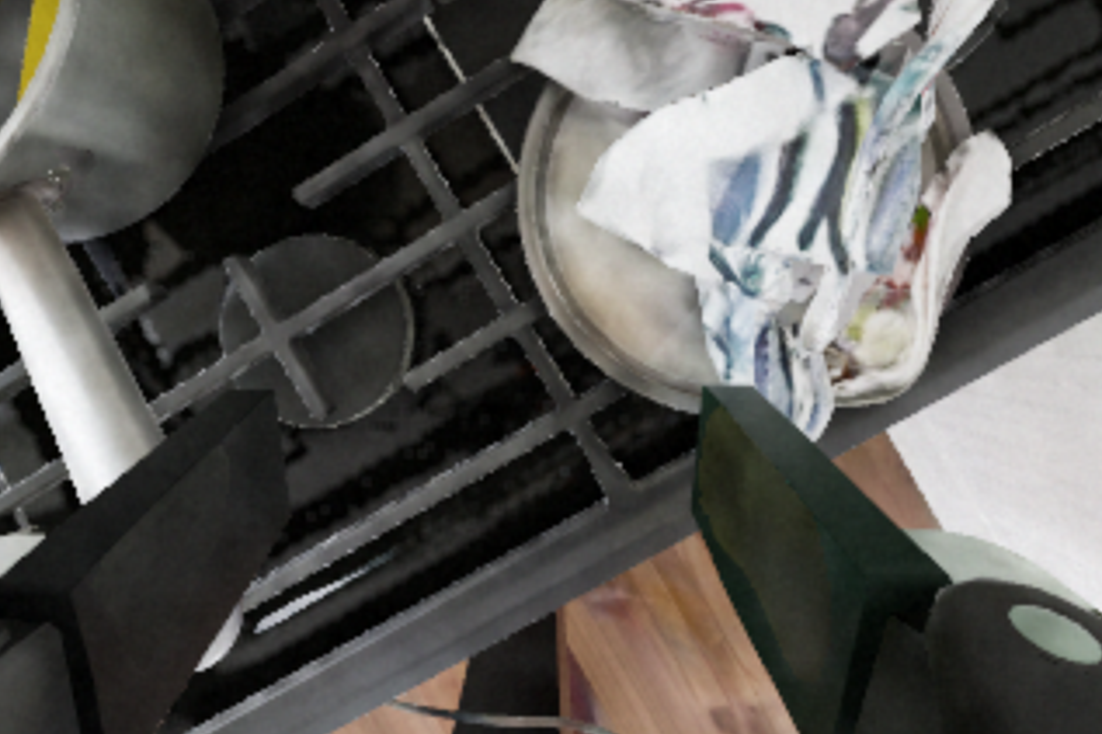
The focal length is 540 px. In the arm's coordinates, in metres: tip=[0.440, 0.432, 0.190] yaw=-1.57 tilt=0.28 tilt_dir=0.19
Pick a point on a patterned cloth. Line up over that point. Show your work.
Patterned cloth: pixel (797, 123)
Spot straight below the gripper: (531, 354)
Gap right in the picture ≈ 0.075 m
Gap up in the picture ≈ 0.070 m
Picture right, in the arm's axes = (cos(yaw), sin(yaw)) = (cos(-1.57), sin(-1.57)) = (0.001, -1.000)
Picture up, in the arm's axes = (-sin(yaw), cos(yaw)) = (1.000, 0.001)
Move = gap right · picture right + gap up · picture up = 0.075 · (0.001, -1.000) + 0.070 · (1.000, 0.001) = (0.070, -0.075) m
Goal = tip + move = (0.440, 0.432) + (0.070, -0.075) = (0.510, 0.357) m
Length of the move = √(0.070² + (-0.075)²) = 0.103 m
Lined up before moving (within 0.02 m)? 0.103 ≥ 0.02, so no
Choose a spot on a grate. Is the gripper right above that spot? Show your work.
Grate: pixel (391, 673)
Spot straight below the gripper: (531, 354)
Gap right in the picture ≈ -0.066 m
Gap up in the picture ≈ -0.151 m
Picture right, in the arm's axes = (cos(yaw), sin(yaw)) = (cos(-1.57), sin(-1.57)) = (0.001, -1.000)
Picture up, in the arm's axes = (-sin(yaw), cos(yaw)) = (1.000, 0.001)
Move = gap right · picture right + gap up · picture up = -0.066 · (0.001, -1.000) + (-0.151) · (1.000, 0.001) = (-0.151, 0.066) m
Goal = tip + move = (0.440, 0.432) + (-0.151, 0.066) = (0.289, 0.498) m
Length of the move = √((-0.151)² + 0.066²) = 0.165 m
Lined up (within 0.02 m)? 0.165 ≥ 0.02, so no
